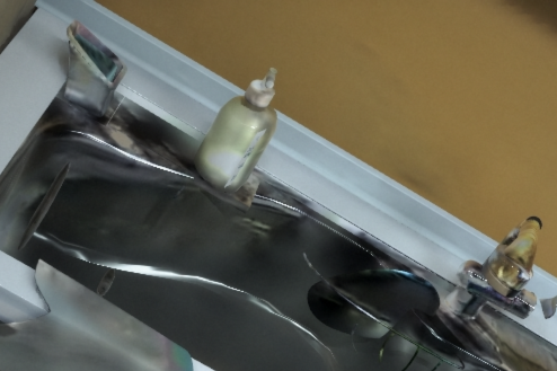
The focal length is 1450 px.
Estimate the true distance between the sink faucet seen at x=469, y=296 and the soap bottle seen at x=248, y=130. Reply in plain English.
Around 0.42 m.

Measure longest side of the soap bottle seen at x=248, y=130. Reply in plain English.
About 0.19 m, I think.

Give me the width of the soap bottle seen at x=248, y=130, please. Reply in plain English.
0.08 m

